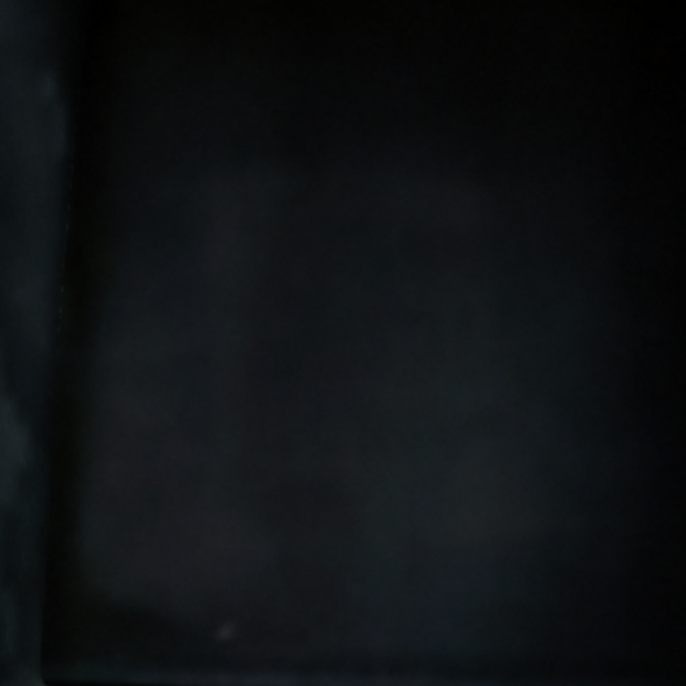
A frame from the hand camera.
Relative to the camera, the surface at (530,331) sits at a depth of 0.192 metres.
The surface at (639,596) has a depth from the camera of 0.176 metres.
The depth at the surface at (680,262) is 0.193 metres.
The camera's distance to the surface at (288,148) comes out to 0.209 metres.
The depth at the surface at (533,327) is 0.192 metres.
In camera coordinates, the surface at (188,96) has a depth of 0.215 metres.
